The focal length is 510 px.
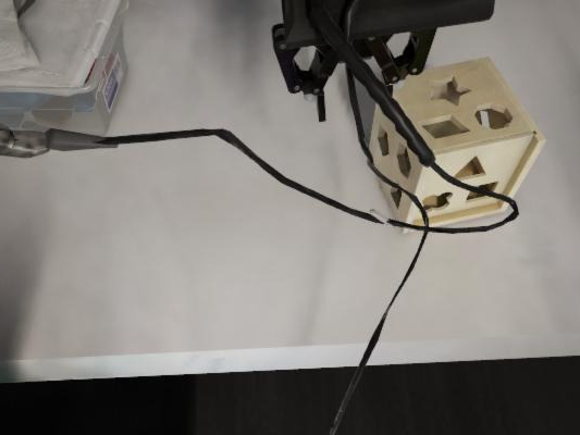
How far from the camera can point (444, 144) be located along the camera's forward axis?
0.570 meters

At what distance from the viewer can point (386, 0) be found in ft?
1.083

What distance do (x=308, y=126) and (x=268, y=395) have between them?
1.074 meters

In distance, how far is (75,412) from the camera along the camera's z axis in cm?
157.9

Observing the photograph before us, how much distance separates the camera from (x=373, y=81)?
1.024ft

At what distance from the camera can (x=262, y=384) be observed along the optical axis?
161.6 cm

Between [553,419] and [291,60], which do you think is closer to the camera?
[291,60]

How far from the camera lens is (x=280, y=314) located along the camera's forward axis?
0.615 meters

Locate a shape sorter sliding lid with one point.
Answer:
(507, 152)

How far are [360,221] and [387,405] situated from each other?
3.522 ft

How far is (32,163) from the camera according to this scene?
756 mm

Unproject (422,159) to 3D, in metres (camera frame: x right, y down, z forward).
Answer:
(0.082, -0.036, 0.324)

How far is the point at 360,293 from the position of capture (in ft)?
2.062

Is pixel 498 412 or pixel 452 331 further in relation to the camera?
pixel 498 412

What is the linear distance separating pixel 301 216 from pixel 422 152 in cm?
37.8

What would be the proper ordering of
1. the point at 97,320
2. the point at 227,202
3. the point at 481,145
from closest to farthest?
the point at 481,145, the point at 97,320, the point at 227,202

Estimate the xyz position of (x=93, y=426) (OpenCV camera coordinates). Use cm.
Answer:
(-60.4, 64.3, 155.5)

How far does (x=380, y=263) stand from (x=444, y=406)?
3.642 ft
